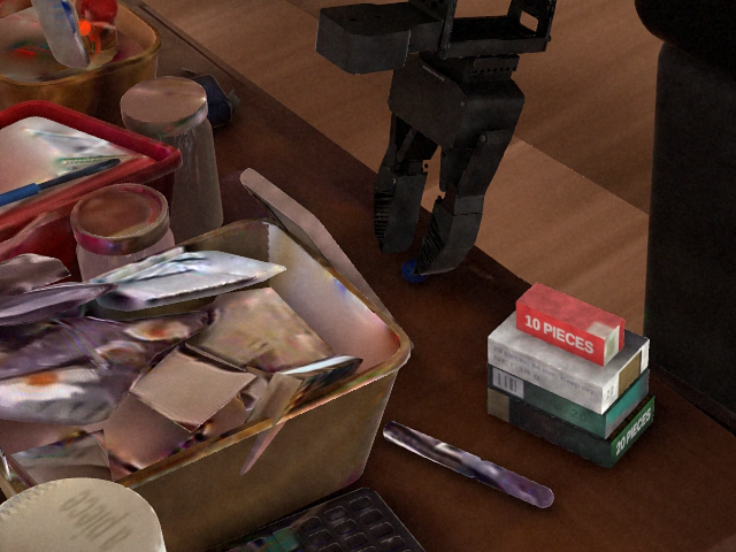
1. Not the pixel distance, the real one: how far is the spot at x=197, y=77 from the white cigarette carton at x=598, y=397? I need it in metres. No need to be exact. Reply in plain English.
Close to 0.54 m.
2. Give me the depth of the crumpled purple cloth at x=50, y=369. I need it in metres. No need to be exact. Reply in plain English.
About 1.05 m from the camera.
3. What depth does the camera see the folded paper at x=197, y=281 at? I need it in metres. No need to be exact. Reply in plain English.
Roughly 1.11 m.
4. What distance separates the folded paper at x=197, y=281 from the crumpled purple cloth at x=50, y=369? I need it in metres. No need to be exact. Reply in plain English.
It comes to 0.12 m.
5. Is the spot at x=197, y=77 more in the foreground than the white cigarette carton at x=598, y=397? (yes/no)
no
6. Do you think the spot at x=40, y=169 or the beige card at x=176, y=393 is closer to the camera? Reply in plain English.
Going with the beige card at x=176, y=393.
